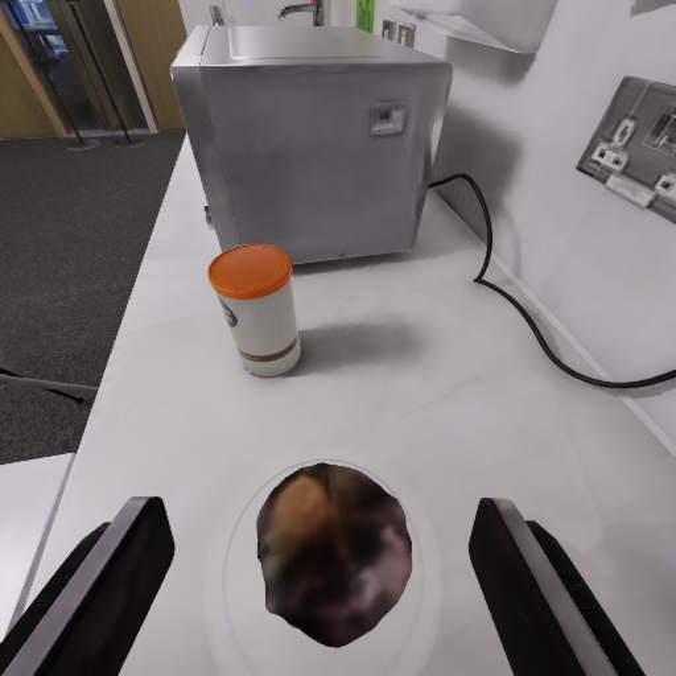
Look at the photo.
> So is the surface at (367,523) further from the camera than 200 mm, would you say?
no
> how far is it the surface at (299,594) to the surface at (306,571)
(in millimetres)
That's roughly 6 mm.
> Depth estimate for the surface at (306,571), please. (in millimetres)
It's 90 mm away.
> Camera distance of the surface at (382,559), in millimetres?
Around 92 mm.
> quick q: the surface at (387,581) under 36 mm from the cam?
no
